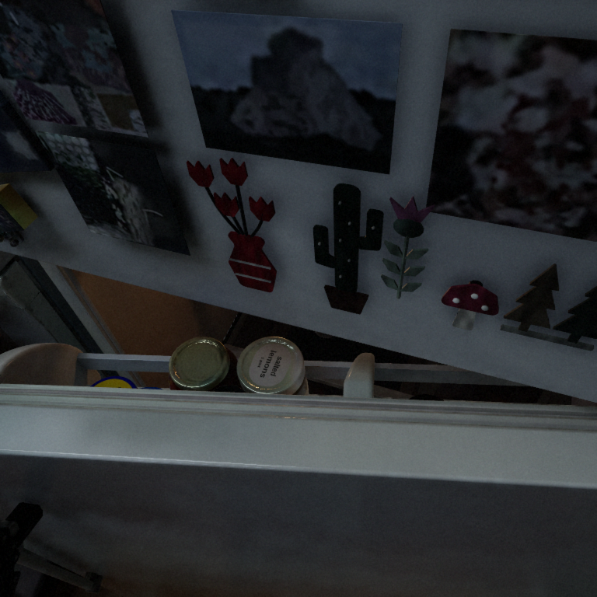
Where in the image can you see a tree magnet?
(541, 289)

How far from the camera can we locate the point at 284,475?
0.350m

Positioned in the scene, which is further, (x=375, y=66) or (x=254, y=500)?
(x=254, y=500)

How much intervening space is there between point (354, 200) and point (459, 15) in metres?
0.096

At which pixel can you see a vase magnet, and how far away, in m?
[263,278], 0.344 m

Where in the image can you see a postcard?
(113,191)

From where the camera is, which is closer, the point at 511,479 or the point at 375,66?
the point at 375,66

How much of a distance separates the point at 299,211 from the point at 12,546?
365 mm

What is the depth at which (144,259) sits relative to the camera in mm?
395

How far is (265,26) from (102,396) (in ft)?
0.996

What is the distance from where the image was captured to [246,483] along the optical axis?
1.213ft

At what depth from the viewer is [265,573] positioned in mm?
625

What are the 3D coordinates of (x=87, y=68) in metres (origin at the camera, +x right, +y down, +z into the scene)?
(-0.104, -0.113, 0.255)

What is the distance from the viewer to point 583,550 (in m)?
0.424

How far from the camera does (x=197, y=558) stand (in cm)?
59.4

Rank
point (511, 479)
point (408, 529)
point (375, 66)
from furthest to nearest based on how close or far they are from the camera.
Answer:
point (408, 529), point (511, 479), point (375, 66)

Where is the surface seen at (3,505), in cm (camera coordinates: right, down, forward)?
(-27.7, 19.4, 48.5)

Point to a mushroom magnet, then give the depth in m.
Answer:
(476,300), 0.287 m

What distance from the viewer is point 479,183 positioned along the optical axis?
234 millimetres

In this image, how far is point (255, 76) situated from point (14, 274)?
0.753m

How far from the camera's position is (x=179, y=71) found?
0.251 m
